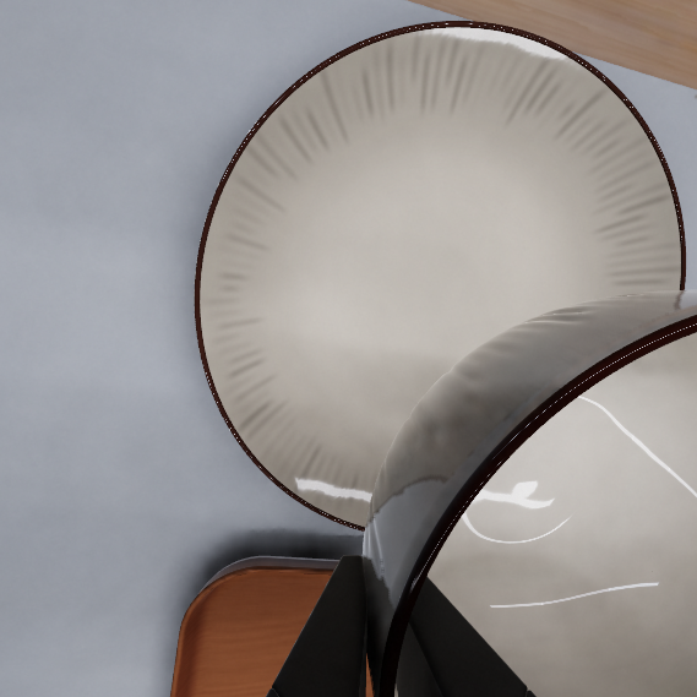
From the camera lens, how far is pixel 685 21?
0.197m

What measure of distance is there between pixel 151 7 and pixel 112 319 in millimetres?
108

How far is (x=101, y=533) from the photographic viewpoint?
17.7cm

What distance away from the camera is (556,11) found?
18.5 centimetres

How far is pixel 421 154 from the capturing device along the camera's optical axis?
0.158m

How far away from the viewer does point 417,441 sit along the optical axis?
2.99 inches

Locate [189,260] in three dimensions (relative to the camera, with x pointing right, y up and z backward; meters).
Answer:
(-0.061, 0.034, -0.160)

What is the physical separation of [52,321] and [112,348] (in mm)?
23

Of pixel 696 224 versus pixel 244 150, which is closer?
pixel 244 150

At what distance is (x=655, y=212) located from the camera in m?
0.162

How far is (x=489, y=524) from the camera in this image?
0.128 m

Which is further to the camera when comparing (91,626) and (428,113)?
(91,626)

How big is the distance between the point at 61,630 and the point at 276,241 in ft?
0.625

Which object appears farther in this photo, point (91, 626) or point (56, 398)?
point (91, 626)

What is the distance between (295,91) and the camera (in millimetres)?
126

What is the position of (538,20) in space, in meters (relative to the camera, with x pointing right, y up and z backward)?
(0.082, 0.142, -0.185)

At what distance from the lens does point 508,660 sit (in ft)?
0.394

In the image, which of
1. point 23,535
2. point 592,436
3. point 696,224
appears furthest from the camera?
point 696,224

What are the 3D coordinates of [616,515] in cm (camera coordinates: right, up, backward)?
(8.0, -5.0, -13.2)

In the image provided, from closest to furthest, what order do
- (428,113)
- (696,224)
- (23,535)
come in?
(428,113) < (23,535) < (696,224)

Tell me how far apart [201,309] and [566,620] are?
0.144 m

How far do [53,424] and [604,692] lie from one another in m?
0.198

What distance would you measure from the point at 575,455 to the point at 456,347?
0.064 m
